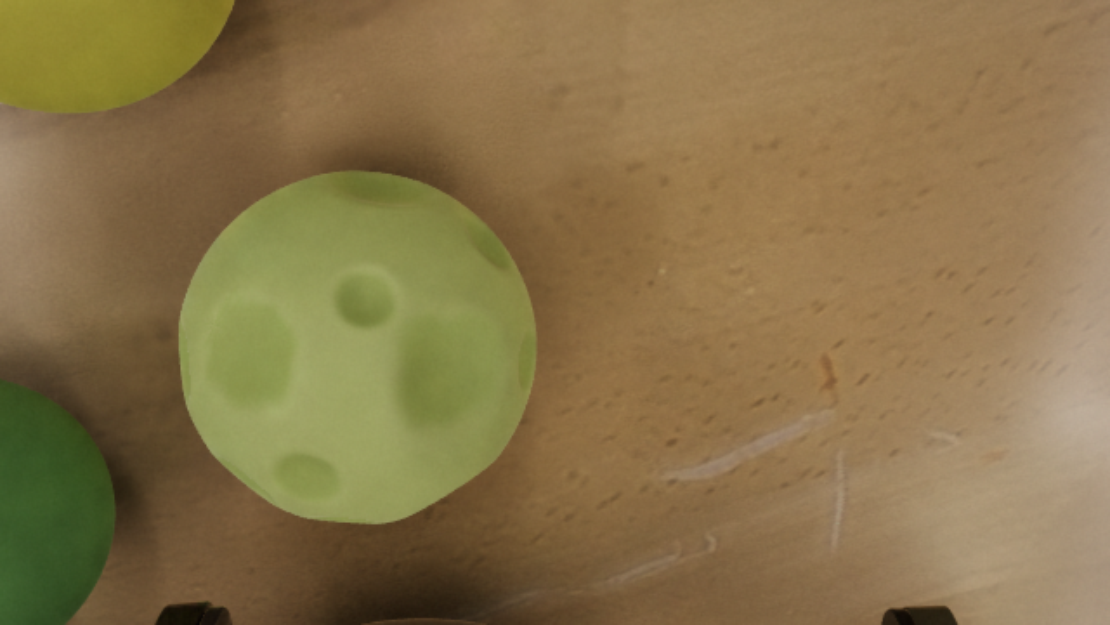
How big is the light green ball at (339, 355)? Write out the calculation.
Actual size ≈ 6.2 cm
Edges: (206, 445), (504, 246)
Apparent size = √((504 − 206)² + (445 − 246)²) = 358 px
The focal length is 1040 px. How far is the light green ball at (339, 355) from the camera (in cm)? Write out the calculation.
Depth = focal length × actual size ÷ apparent size = 1040 × 6.2 ÷ 358 = 18.0 cm
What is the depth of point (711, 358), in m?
0.231
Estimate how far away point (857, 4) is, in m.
0.204
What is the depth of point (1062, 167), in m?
0.216
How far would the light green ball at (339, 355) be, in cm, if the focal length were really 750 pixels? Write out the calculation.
Depth = focal length × actual size ÷ apparent size = 750 × 6.2 ÷ 358 = 13.0 cm
